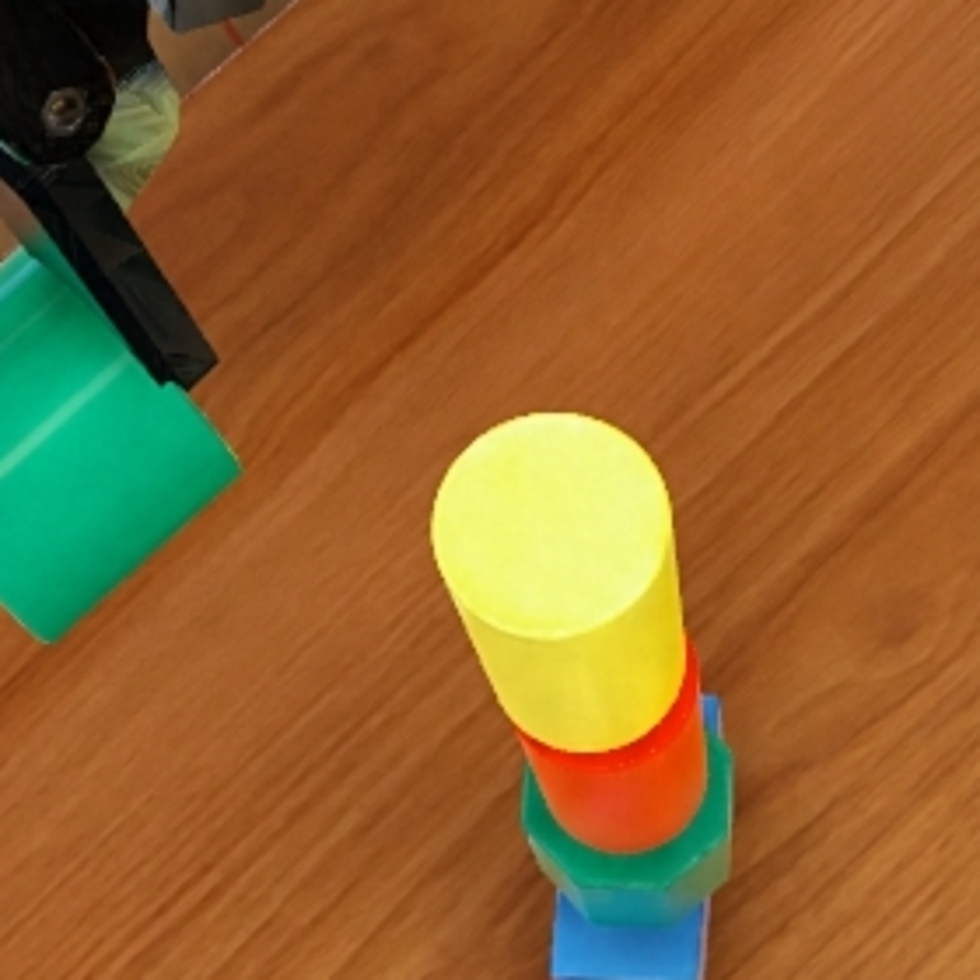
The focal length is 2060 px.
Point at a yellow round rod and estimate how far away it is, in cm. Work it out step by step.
Position in the image: (516, 547)
Edges: (465, 628), (671, 535)
Span in the image = sqrt((671 - 465)^2 + (628 - 535)^2) = 226 px
True span: about 3.0 cm
Distance from the camera = focal length * true span / span in the image = 2060 * 3.0 / 226 = 27.3 cm
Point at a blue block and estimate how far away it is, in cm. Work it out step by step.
Position in the image: (603, 950)
Edges: (553, 942), (706, 952)
Span in the image = sqrt((706 - 553)^2 + (952 - 942)^2) = 153 px
True span: about 3.0 cm
Distance from the camera = focal length * true span / span in the image = 2060 * 3.0 / 153 = 40.4 cm
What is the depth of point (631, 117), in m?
0.502
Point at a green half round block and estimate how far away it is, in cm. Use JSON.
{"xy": [106, 449], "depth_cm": 21.9}
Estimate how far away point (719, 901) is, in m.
0.451
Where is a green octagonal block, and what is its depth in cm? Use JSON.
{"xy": [572, 869], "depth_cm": 36.8}
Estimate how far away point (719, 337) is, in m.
0.486
